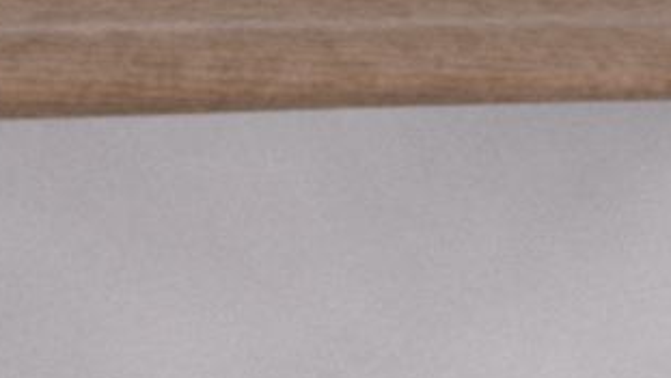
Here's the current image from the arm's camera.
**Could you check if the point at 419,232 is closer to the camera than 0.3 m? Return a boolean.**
false

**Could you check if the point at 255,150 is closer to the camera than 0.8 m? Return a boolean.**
true

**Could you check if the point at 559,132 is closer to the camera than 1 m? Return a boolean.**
true

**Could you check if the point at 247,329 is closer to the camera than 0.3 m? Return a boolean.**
false

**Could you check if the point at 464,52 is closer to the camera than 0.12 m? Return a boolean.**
false

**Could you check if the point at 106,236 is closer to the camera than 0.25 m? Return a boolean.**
false

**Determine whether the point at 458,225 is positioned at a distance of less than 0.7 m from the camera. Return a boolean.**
true

